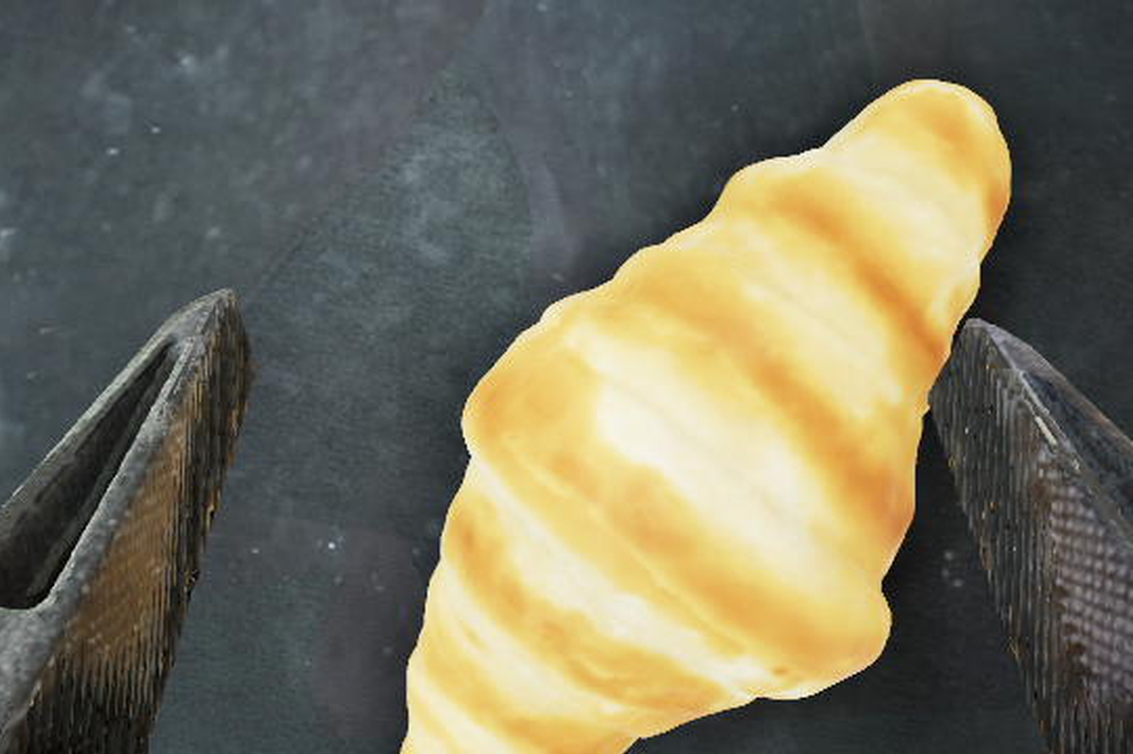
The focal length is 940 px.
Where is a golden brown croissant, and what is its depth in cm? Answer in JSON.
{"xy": [713, 526], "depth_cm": 13.3}
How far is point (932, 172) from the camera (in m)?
0.150
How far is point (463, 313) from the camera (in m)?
0.180
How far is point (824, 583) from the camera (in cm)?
13.6
